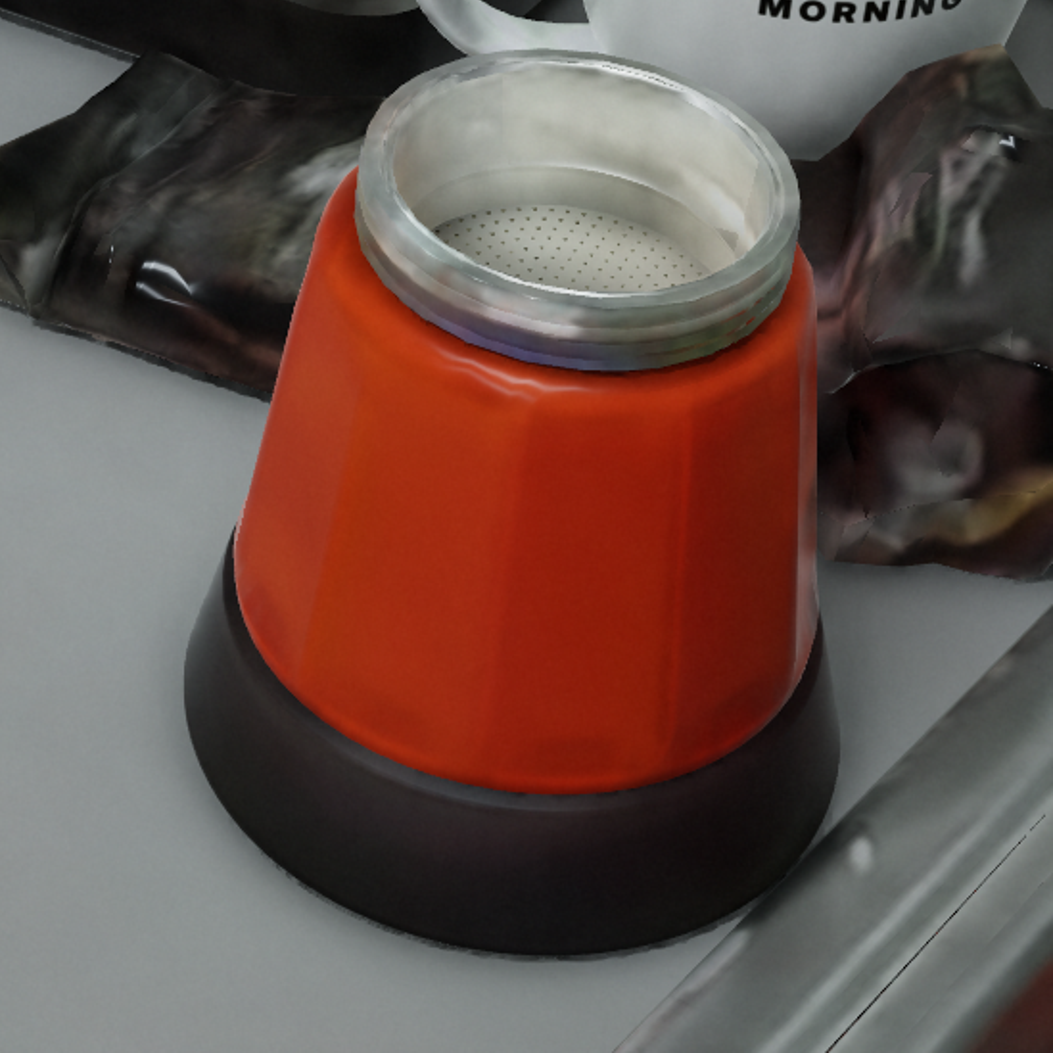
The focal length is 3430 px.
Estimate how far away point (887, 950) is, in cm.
57.3
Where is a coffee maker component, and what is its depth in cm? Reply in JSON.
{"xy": [455, 169], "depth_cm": 57.3}
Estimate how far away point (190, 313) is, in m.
0.68
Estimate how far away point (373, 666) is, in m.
0.56
